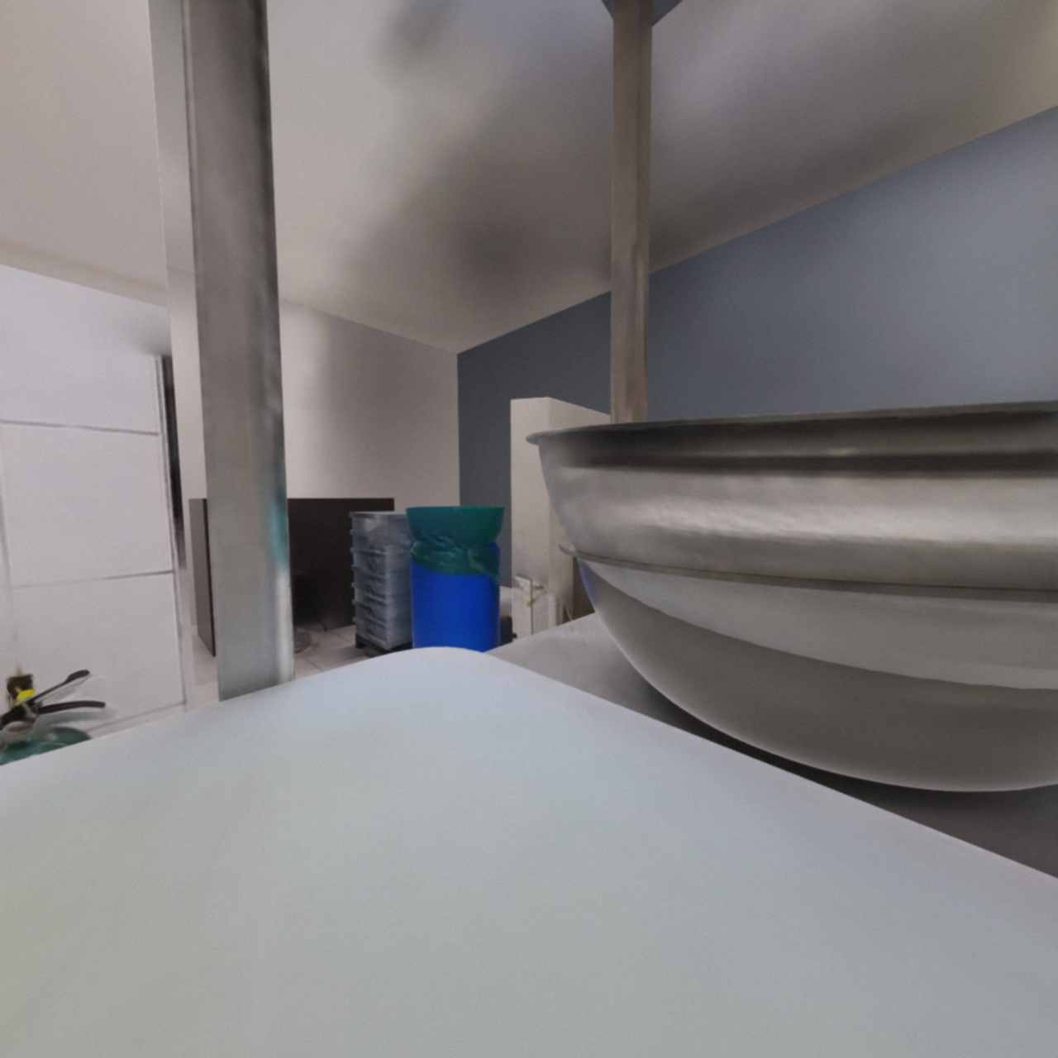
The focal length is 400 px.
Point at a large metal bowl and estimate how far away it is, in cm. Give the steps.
Position in the image: (765, 498)
Endpoints: (791, 413), (791, 576)
Apparent span = 576 - 413 = 163 px
Physical span ~ 3.5 cm
Distance = focal length * physical span / apparent span = 400 * 3.5 / 163 = 8.6 cm
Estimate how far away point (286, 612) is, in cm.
13.2
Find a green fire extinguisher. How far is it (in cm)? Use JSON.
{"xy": [25, 704], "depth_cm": 69.0}
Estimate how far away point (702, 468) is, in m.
0.095
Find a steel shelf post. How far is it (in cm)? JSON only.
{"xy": [245, 491], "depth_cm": 12.3}
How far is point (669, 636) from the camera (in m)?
0.124
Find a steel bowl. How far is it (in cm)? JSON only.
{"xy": [925, 728], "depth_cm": 9.3}
